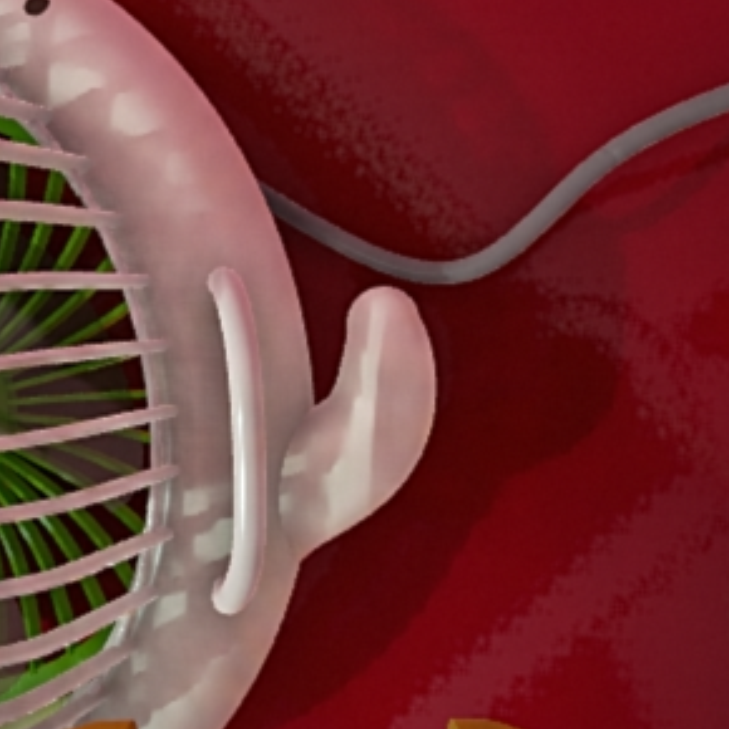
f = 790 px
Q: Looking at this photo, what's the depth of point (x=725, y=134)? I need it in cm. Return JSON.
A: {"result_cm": 21.2}
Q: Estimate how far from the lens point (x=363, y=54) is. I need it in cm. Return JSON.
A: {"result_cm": 22.4}
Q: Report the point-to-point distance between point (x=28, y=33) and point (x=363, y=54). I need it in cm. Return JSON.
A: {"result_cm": 9.2}
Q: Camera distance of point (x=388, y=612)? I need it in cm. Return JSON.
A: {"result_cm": 23.0}
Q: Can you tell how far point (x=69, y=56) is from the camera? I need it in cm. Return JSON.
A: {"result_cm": 16.8}
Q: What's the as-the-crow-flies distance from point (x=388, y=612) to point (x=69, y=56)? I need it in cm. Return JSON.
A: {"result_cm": 16.8}
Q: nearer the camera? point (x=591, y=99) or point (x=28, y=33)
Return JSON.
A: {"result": "point (x=28, y=33)"}
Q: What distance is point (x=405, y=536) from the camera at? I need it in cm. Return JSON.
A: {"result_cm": 22.8}
